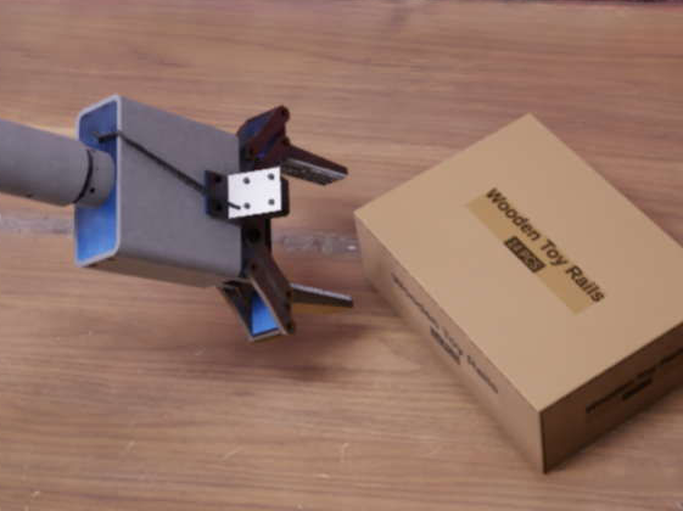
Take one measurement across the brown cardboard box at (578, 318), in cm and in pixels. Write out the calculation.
Real size ≈ 21.4 cm
Edge pixels: (440, 163), (654, 403)
Apparent size = √((654 − 440)² + (403 − 163)²) = 322 px
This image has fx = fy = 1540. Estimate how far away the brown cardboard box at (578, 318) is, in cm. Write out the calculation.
Distance = focal length × real size ÷ apparent size = 1540 × 21.4 ÷ 322 = 102.3 cm
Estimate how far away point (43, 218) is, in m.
1.154
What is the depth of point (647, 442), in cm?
94.9
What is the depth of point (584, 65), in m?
1.183
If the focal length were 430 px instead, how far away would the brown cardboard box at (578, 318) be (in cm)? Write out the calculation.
Distance = focal length × real size ÷ apparent size = 430 × 21.4 ÷ 322 = 28.6 cm
